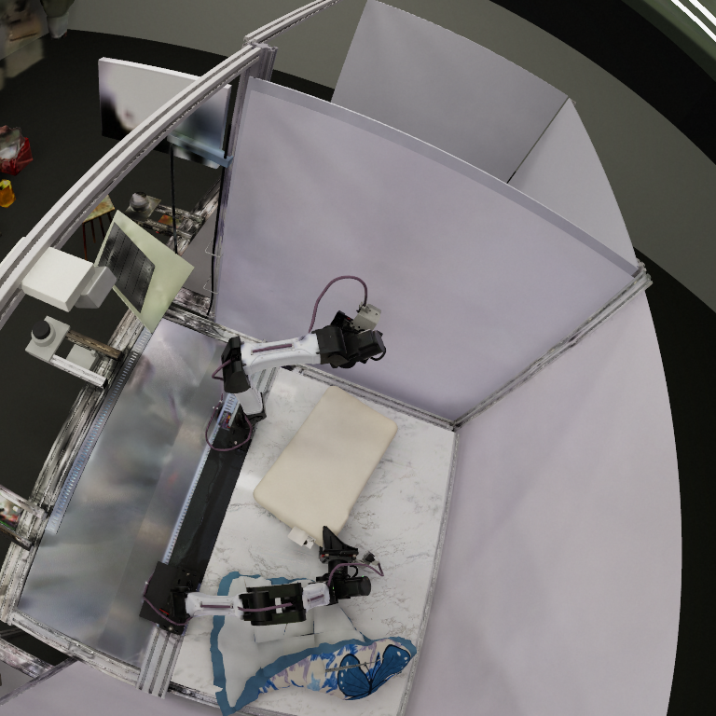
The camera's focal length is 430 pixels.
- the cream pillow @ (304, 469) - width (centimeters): 27
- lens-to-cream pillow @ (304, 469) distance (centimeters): 128
